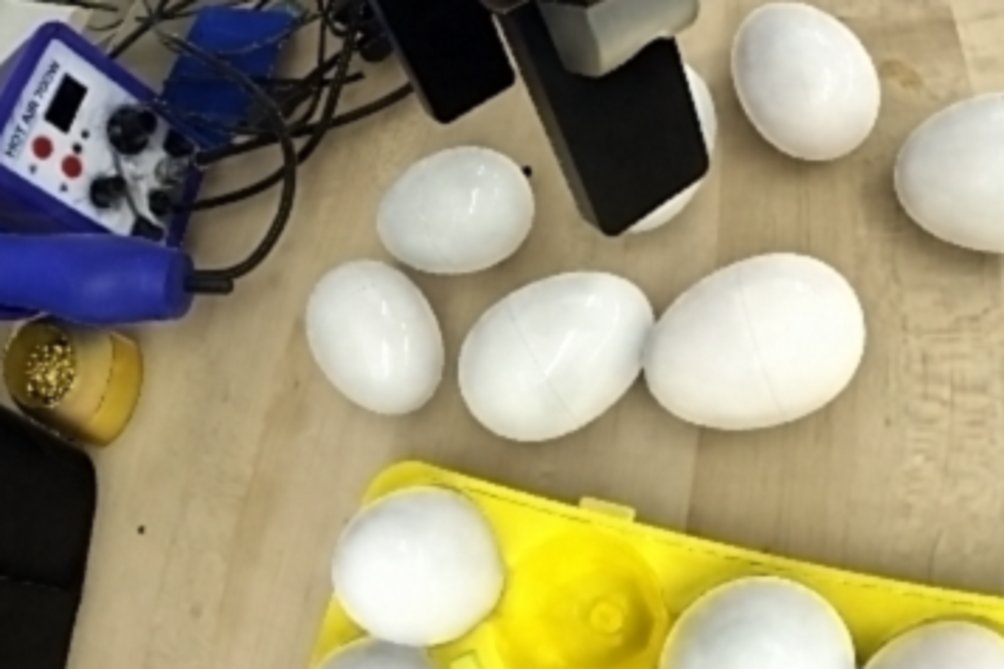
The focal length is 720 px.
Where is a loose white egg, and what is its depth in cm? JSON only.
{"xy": [566, 319], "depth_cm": 19.6}
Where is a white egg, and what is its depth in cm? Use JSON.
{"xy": [406, 546], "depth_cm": 16.6}
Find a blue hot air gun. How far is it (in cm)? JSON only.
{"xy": [139, 290], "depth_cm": 27.7}
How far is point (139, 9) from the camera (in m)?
0.447
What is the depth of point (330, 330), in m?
0.237
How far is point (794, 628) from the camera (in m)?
0.120
